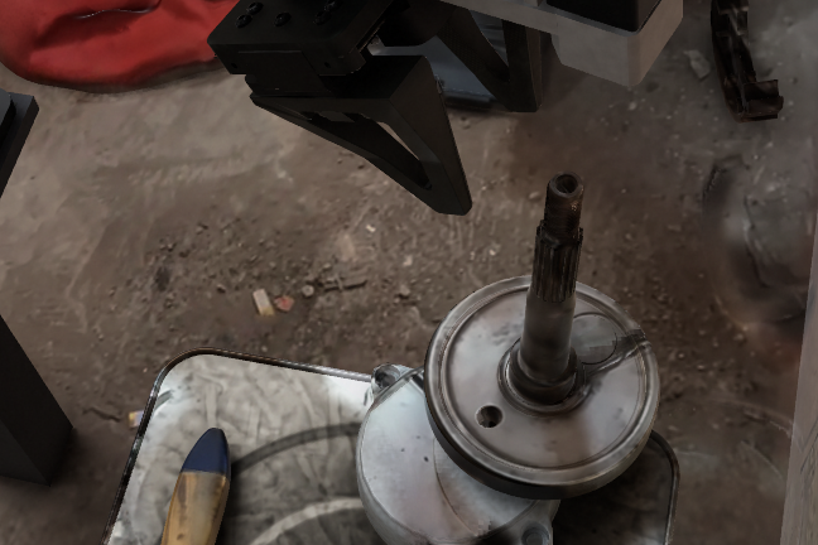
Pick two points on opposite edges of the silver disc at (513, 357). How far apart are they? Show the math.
True size ~ 9.5 cm
Opposite edges: (424, 395), (625, 310)
Size in pixels = sqrt((625 - 424)**2 + (395 - 310)**2) = 218 px
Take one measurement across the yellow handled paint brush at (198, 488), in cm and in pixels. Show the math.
True size ~ 2.3 cm
Opposite edges: (176, 483), (227, 495)
Size in pixels = sqrt((227 - 176)**2 + (495 - 483)**2) = 52 px
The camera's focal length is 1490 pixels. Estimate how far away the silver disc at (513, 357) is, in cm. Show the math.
Distance from the camera = focal length * true size / size in pixels = 1490 * 9.5 / 218 = 64.9 cm
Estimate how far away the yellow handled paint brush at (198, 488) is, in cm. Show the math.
Distance from the camera = focal length * true size / size in pixels = 1490 * 2.3 / 52 = 65.9 cm
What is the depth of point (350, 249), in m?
1.03
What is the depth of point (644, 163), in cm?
104.1
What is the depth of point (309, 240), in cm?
103.2
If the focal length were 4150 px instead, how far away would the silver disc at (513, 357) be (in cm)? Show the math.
Distance from the camera = focal length * true size / size in pixels = 4150 * 9.5 / 218 = 180.8 cm
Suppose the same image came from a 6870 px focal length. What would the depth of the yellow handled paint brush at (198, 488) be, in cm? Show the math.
Distance from the camera = focal length * true size / size in pixels = 6870 * 2.3 / 52 = 303.9 cm
